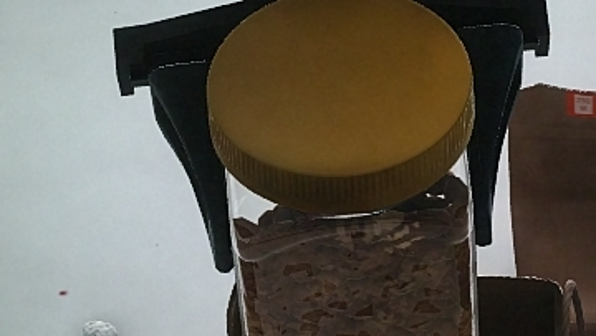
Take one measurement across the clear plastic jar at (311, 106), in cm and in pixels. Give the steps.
Actual span: about 9.1 cm
Opposite edges: (207, 106), (475, 106)
Span in pixels = 475 - 207 = 268 px
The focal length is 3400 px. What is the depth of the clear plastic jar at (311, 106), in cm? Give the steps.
Distance from the camera = focal length * actual span / span in pixels = 3400 * 9.1 / 268 = 115.4 cm
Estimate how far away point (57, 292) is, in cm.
168.7
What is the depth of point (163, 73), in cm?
122.4
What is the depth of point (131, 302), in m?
1.681
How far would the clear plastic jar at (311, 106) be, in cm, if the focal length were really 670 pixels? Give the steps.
Distance from the camera = focal length * actual span / span in pixels = 670 * 9.1 / 268 = 22.8 cm
